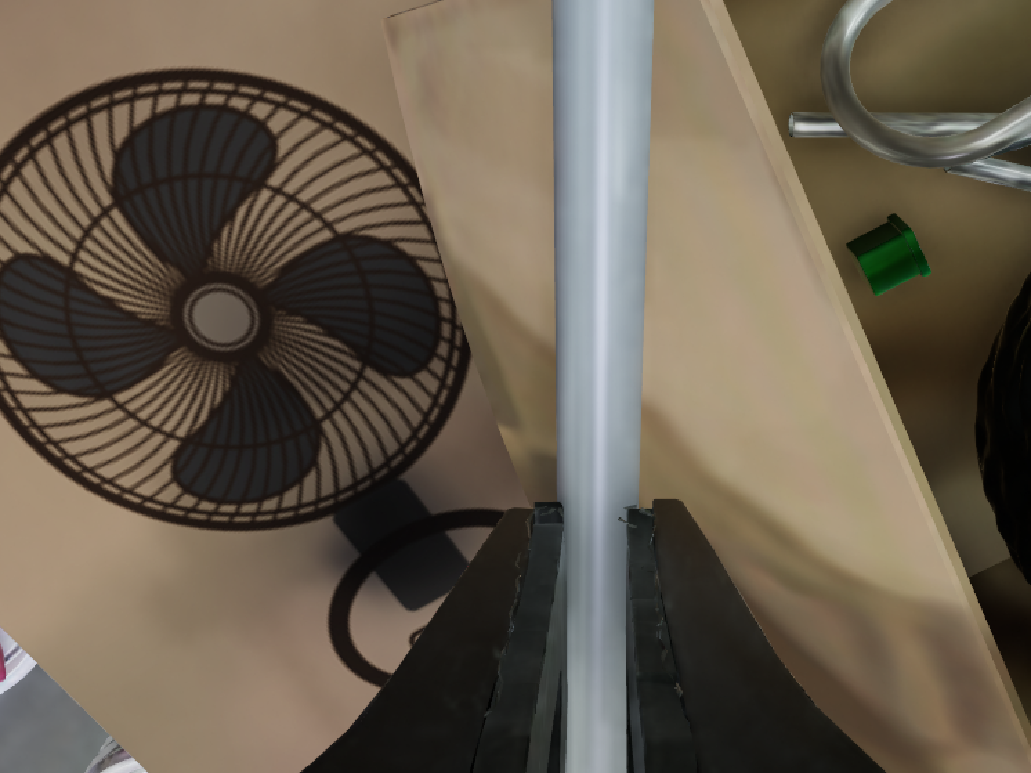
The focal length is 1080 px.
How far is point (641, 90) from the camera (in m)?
0.078
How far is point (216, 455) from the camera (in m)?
0.296
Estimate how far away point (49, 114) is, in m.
0.261
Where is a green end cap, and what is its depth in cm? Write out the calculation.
Pixel: (874, 252)
Opposite edges: (858, 270), (917, 241)
Span in the image = sqrt((917 - 858)^2 + (270 - 241)^2) = 66 px
Real span ≈ 1.7 cm
Depth = focal length * real span / span in the image = 1080 * 1.7 / 66 = 27.8 cm
